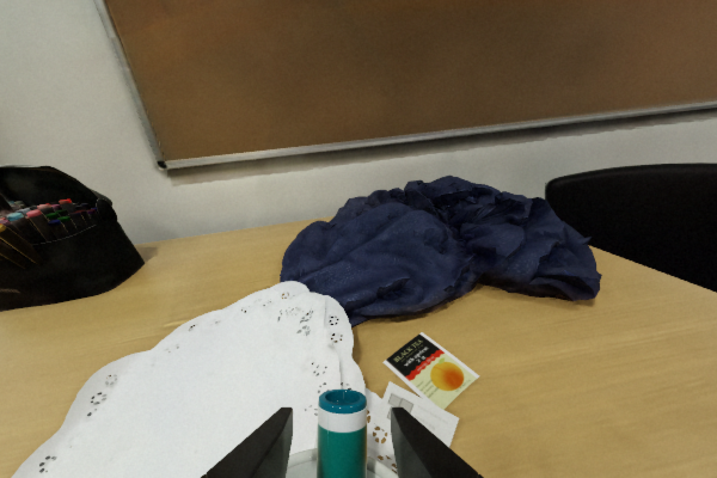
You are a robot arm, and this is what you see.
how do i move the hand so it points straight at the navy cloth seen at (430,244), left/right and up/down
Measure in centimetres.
right by 12.6; up by 6.7
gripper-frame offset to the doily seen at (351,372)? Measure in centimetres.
right by 0.9; down by 4.7; forward by 12.7
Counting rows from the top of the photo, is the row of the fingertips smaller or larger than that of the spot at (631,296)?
larger
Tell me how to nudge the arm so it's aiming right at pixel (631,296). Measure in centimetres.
right by 34.2; up by 0.4
